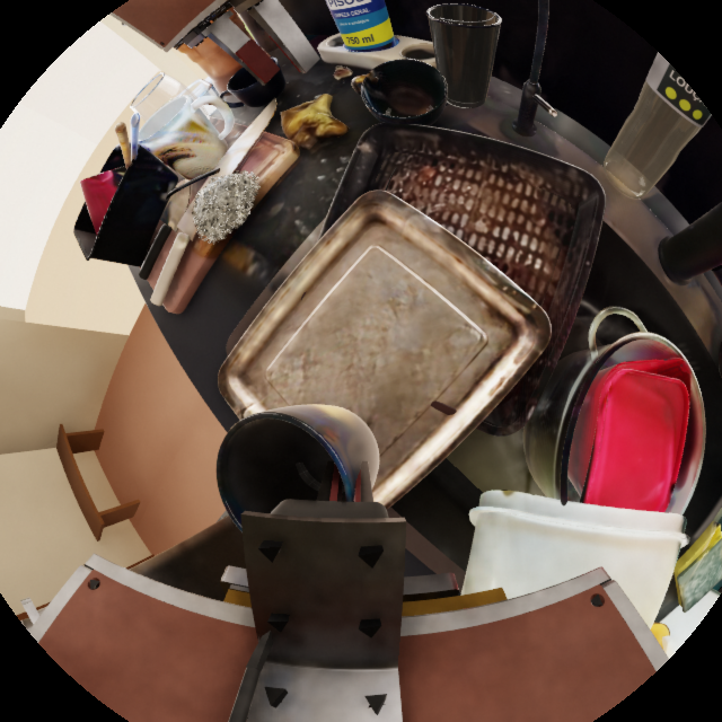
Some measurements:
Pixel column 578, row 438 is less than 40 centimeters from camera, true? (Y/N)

Y

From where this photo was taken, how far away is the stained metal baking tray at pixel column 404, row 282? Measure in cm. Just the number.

24.7

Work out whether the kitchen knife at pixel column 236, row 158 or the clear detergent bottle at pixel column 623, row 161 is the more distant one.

kitchen knife

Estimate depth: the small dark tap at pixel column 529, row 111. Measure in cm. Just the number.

18.6

